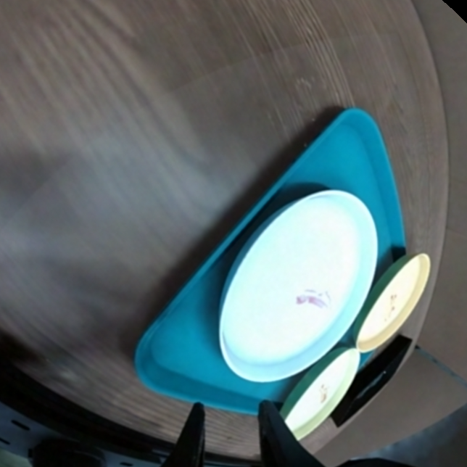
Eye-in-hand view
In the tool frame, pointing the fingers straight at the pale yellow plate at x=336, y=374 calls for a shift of 19.1 cm right and 20.0 cm down.
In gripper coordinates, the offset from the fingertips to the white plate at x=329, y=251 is 9.5 cm right, 3.3 cm up and 12.6 cm forward.
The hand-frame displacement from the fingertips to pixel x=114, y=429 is 11.0 cm left, 11.9 cm down and 3.7 cm forward.
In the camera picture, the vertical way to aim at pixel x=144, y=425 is down.
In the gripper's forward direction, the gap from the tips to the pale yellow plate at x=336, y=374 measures 17.0 cm.
